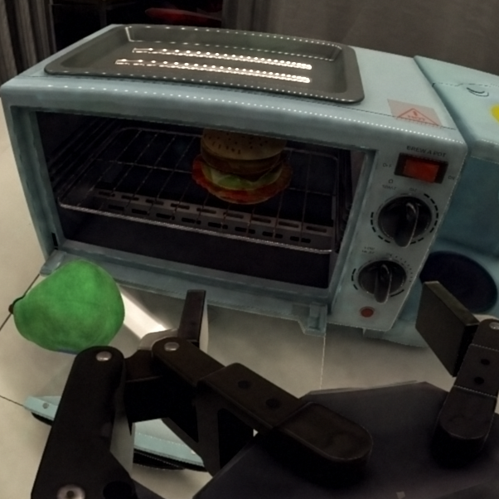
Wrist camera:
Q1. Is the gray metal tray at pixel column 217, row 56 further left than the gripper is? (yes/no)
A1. yes

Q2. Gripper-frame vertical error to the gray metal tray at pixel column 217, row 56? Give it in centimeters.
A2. up by 11.8 cm

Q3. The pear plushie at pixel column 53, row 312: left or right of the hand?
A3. left

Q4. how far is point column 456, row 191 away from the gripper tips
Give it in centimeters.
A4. about 27.5 cm

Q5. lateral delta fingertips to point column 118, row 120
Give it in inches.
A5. left by 6.1 in

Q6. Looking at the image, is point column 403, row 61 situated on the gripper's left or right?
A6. right

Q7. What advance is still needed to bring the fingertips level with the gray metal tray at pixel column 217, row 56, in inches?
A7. about 8.0 in

